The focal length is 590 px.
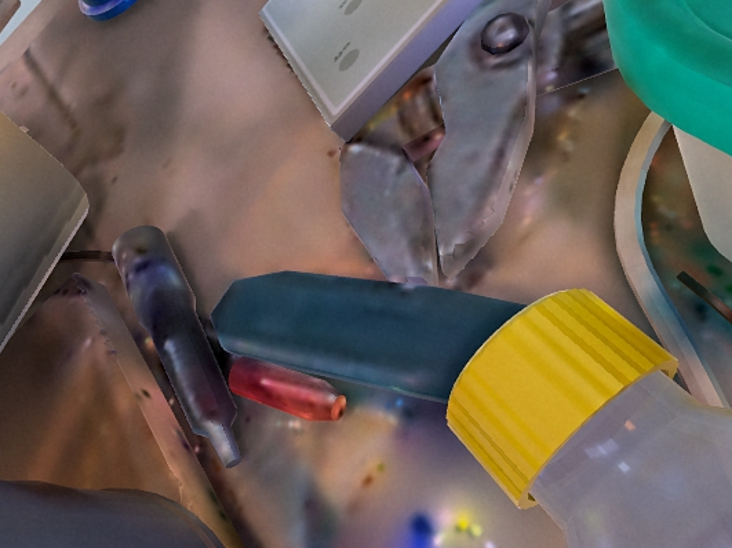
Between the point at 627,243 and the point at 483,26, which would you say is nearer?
the point at 627,243

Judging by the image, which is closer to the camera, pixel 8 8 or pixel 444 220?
pixel 444 220

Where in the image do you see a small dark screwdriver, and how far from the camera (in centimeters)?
(178, 329), 15.5 centimeters

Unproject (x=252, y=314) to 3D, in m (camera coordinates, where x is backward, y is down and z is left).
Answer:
(-0.150, 0.010, 0.029)

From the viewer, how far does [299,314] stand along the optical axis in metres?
0.143

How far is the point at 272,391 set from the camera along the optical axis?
5.49 inches

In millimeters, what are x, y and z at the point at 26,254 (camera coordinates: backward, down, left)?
(-177, -6, 104)

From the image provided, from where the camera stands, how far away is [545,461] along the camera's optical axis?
78 mm

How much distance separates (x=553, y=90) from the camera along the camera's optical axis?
0.482ft

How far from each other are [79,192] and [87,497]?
120 mm

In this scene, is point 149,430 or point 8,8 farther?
point 8,8

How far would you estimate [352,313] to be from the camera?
0.136 meters

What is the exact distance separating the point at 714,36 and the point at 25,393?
185 millimetres

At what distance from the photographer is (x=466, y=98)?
139mm

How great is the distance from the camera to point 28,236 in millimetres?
177

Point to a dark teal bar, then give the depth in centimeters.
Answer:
(309, 311), 14.2 centimeters

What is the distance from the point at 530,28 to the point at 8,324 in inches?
6.57

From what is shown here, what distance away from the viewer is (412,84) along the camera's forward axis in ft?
0.517

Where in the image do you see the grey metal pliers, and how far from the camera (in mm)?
(385,208), 146 mm

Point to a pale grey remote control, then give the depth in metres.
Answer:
[350, 25], 0.164 metres

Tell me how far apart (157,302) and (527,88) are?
108 millimetres
